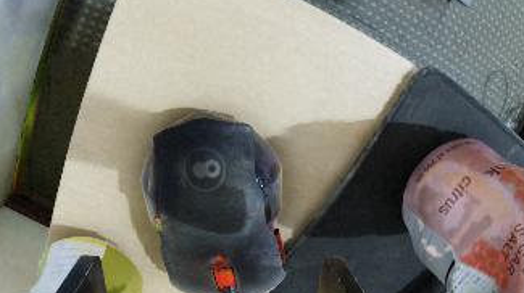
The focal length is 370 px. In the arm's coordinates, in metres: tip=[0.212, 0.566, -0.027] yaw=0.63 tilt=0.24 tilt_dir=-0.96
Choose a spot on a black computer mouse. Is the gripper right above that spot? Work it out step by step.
Black computer mouse: at (187, 173)
Spot straight below the gripper: (212, 226)
Error right in the picture ≈ -0.010 m
Error up in the picture ≈ 0.020 m
Picture right, in the arm's axes = (cos(yaw), sin(yaw)) = (cos(0.63), sin(0.63)) = (0.808, 0.589)
Picture up, in the arm's axes = (-sin(yaw), cos(yaw)) = (-0.589, 0.808)
Move = error right · picture right + error up · picture up = -0.010 · (0.808, 0.589) + 0.020 · (-0.589, 0.808) = (-0.020, 0.010) m
New position = tip + move = (0.212, 0.566) + (-0.020, 0.010) = (0.192, 0.576) m
Length of the move = √((-0.020)² + 0.010²) = 0.022 m
Lined up (within 0.02 m)? 0.022 ≥ 0.02, so no
